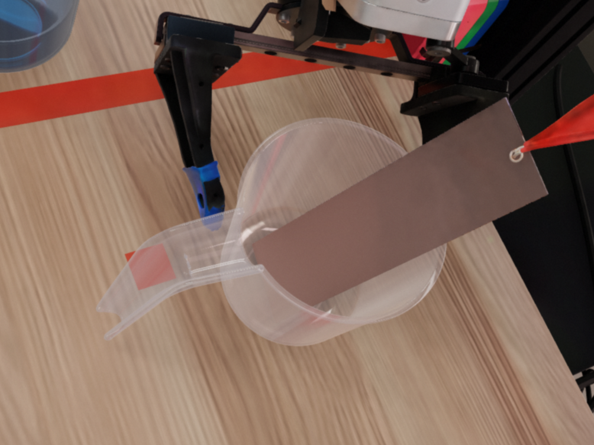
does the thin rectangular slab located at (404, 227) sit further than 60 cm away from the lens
no
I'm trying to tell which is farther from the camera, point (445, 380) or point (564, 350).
The farther one is point (564, 350).
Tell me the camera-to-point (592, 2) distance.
I'd say 43.4 cm.
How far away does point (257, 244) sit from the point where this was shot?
Point (257, 244) sits about 36.8 cm away.
